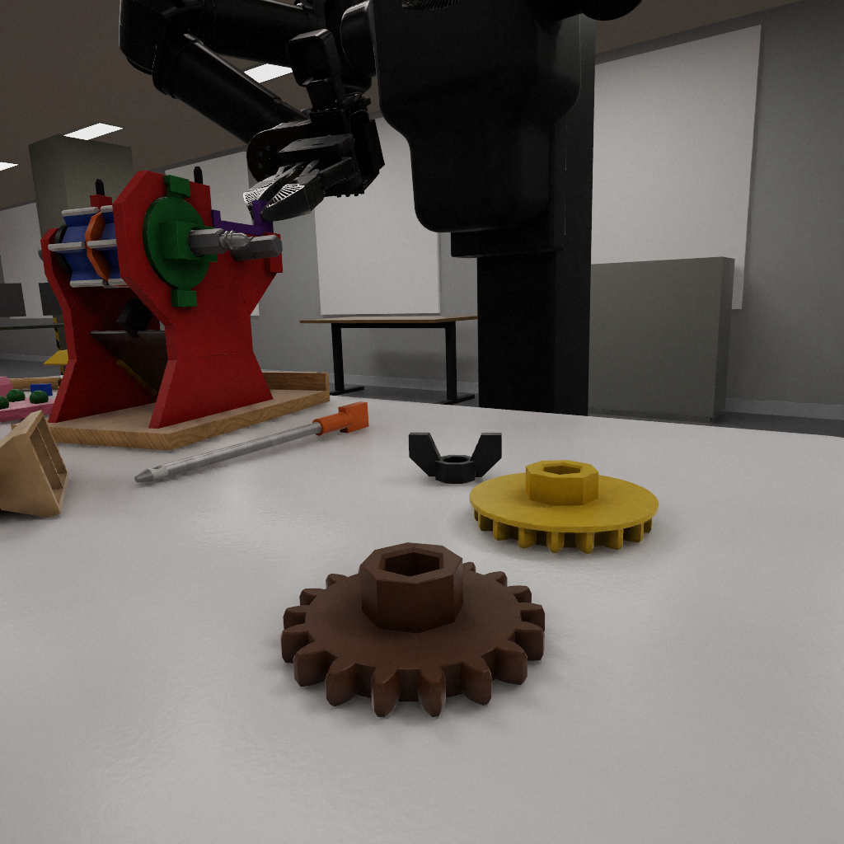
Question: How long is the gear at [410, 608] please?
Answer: 78 mm.

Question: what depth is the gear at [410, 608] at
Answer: 182 mm.

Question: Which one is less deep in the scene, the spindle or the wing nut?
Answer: The wing nut.

